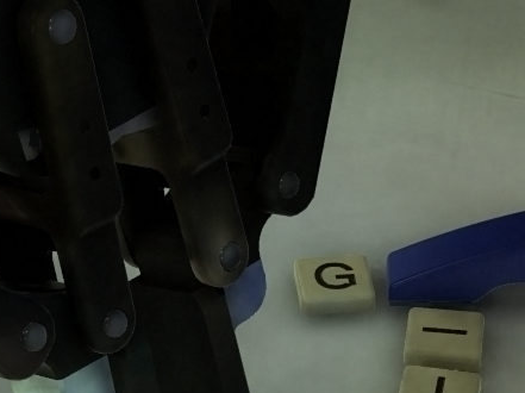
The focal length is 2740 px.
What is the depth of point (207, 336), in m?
0.515
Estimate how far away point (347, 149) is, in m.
0.767
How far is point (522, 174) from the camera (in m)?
0.757
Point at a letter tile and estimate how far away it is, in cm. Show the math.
Position in the image: (462, 336)
Edges: (406, 335), (482, 342)
Span in pixels = √((482 − 406)² + (342 − 335)²) = 76 px
Physical span ≈ 1.9 cm
Distance = focal length × physical span / span in pixels = 2740 × 1.9 / 76 = 68.5 cm
